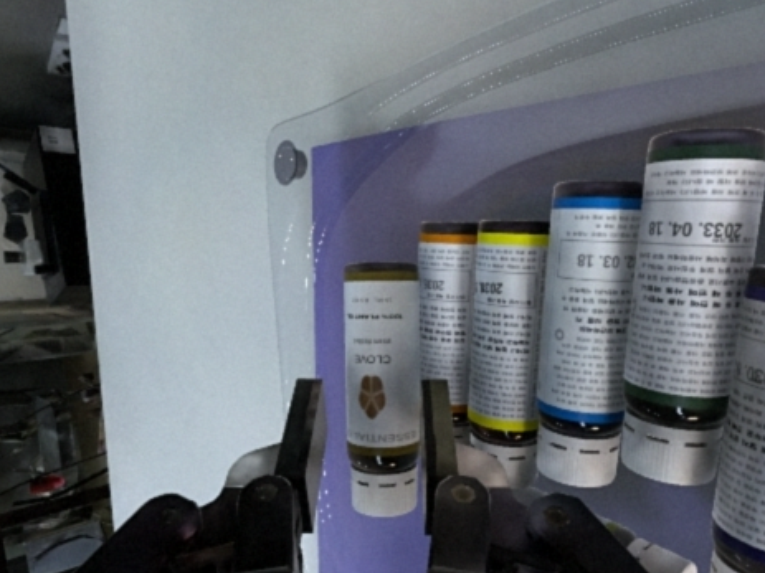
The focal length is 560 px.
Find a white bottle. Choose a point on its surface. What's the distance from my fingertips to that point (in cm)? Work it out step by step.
Where the fingertips would meet: at (372, 404), depth ≈ 16.6 cm
White bottle: at (377, 286), depth ≈ 16.5 cm
Ahead = object depth - fingertip depth = 16.5 - 16.6 = -0.1 cm
Right of the fingertips ≈ 0.1 cm
Down from the fingertips ≈ -3.4 cm
Distance = √(ahead² + right² + down²) = √((-0.1)² + 0.1² + (-3.4)²) = 3.4 cm
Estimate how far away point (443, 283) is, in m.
0.170
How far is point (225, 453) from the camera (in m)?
0.361
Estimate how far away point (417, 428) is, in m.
0.175
